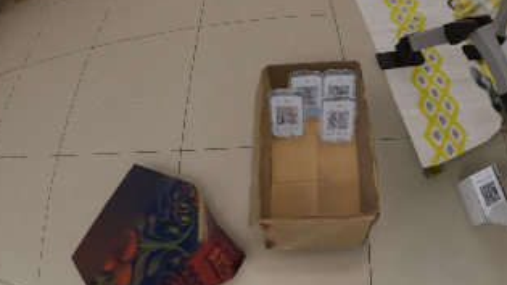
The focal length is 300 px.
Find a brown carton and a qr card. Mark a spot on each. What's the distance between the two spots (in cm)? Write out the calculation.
Brown carton: pixel (345, 203), depth ~ 85.7 cm
Qr card: pixel (485, 184), depth ~ 75.7 cm
Offset in the image plane ~ 45.9 cm
Depth offset = 85.7 - 75.7 = 10.0 cm
Distance = sqrt(offset in the image plane**2 + depth offset**2) = sqrt(45.9**2 + 10.0**2) = 47.0 cm
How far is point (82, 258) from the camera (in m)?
0.85
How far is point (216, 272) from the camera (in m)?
0.78
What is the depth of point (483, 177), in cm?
76.6
